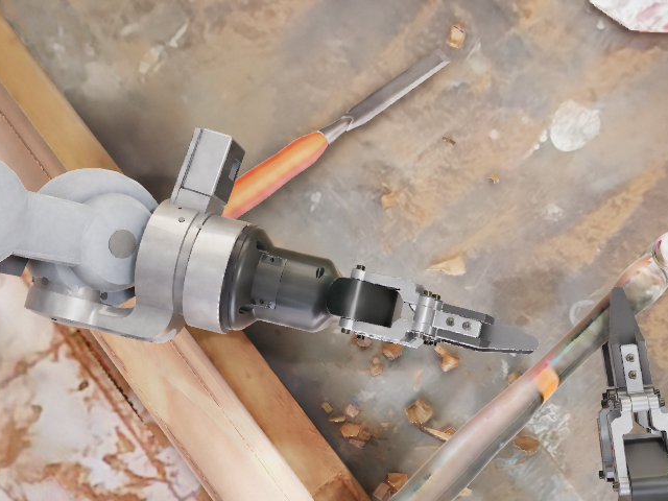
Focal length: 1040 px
Input: Tell me how far into the scene point 192,440 sits, measured from the camera. Use a full sentence.
Output: The distance from the camera to point 192,440 is 1.246 m.
Input: How far is the orange handled chisel at 292,160 from where the picture was taken? Use a full sentence.
Output: The orange handled chisel at 292,160 is at a depth of 0.822 m.
Input: How far away does point 65,233 sit from the point where this was shot? Use a full sentence.
Output: The distance from the camera to point 65,233 is 0.644 m.
Input: Measured from the camera, is point 248,295 farther than point 47,484? (Y/N)
Output: N.
Input: How far apart, point to point, are the orange handled chisel at 292,160 and point 643,389? Use a full sentence.
Output: The actual distance between the orange handled chisel at 292,160 and point 643,389 is close to 0.341 m.
Input: Estimate how far point 143,376 lies from point 65,233 in the physical scene. Use a full sentence.
Output: The Euclidean distance from point 65,233 to point 143,376 measures 0.667 m.
